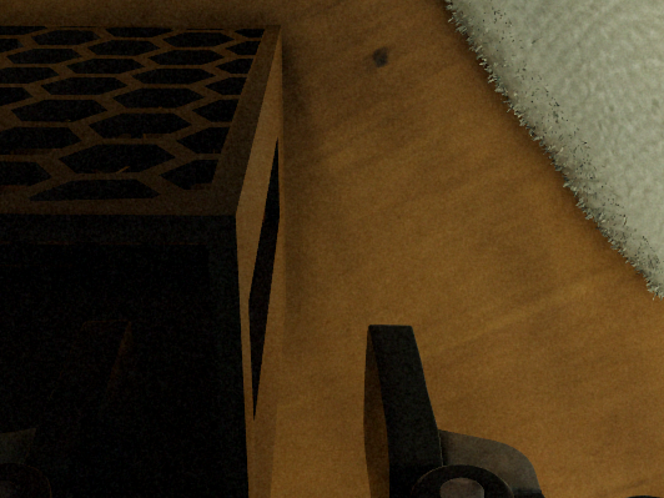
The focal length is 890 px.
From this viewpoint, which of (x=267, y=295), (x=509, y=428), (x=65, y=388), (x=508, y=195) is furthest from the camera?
(x=509, y=428)

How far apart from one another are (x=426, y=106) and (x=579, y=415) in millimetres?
113

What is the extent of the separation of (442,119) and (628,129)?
4.8 cm

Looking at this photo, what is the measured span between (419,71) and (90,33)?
3.36 inches

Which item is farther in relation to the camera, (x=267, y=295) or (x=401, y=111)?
(x=401, y=111)

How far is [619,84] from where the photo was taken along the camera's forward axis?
0.224 meters

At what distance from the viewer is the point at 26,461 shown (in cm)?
10.6

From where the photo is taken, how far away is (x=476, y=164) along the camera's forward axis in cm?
25.0

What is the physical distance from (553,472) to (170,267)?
0.466ft

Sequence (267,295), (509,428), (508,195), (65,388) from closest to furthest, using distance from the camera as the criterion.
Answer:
(65,388)
(267,295)
(508,195)
(509,428)

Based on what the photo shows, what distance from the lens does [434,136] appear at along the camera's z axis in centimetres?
24.6

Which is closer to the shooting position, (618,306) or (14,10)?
(14,10)

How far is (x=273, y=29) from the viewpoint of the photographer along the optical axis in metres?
0.227

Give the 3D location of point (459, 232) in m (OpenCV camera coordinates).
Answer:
(0.037, -0.005, 0.258)

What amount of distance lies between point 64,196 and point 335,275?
0.147 meters

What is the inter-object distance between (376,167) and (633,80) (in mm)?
70

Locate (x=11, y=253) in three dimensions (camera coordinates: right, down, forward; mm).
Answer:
(-92, 1, 255)

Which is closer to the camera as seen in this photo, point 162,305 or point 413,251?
point 162,305

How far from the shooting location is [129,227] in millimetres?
110

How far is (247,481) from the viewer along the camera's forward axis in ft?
0.414

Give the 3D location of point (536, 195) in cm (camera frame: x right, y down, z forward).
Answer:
(5.7, -1.5, 25.4)

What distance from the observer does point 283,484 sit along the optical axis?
0.964 ft

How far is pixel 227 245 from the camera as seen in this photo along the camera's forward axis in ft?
0.365
